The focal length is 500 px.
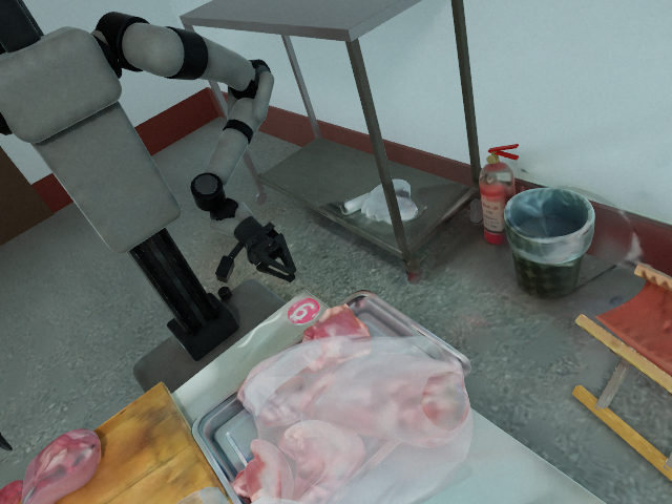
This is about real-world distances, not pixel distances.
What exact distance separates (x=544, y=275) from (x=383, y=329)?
26.02 inches

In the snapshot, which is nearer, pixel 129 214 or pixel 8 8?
pixel 8 8

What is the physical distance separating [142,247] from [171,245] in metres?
0.068

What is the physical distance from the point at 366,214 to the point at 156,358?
0.841 meters

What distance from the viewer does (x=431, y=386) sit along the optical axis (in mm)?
786

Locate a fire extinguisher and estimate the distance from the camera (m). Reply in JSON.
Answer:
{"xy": [492, 175], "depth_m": 1.555}

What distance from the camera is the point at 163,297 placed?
129.1 centimetres

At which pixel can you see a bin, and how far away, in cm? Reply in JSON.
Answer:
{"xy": [559, 224], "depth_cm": 147.6}

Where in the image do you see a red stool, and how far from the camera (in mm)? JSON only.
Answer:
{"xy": [647, 318], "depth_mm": 1052}

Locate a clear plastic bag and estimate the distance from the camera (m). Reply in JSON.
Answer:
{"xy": [314, 429], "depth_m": 0.744}

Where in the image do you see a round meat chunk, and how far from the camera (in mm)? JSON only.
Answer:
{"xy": [60, 462], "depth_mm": 866}

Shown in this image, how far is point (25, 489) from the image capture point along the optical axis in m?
0.861

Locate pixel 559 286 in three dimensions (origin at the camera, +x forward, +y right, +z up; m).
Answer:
(1.448, 0.646, -0.099)

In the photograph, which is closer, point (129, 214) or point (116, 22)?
point (116, 22)

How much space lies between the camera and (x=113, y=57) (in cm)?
89.1

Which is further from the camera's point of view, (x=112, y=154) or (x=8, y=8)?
(x=112, y=154)

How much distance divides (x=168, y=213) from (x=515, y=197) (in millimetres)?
973

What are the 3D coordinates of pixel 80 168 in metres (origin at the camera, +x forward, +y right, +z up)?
(0.932, -0.476, 0.155)

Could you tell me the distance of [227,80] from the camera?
1029mm

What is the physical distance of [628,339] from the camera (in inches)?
40.14

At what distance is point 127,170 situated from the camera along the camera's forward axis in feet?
3.240

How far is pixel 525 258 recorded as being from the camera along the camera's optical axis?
4.663 ft
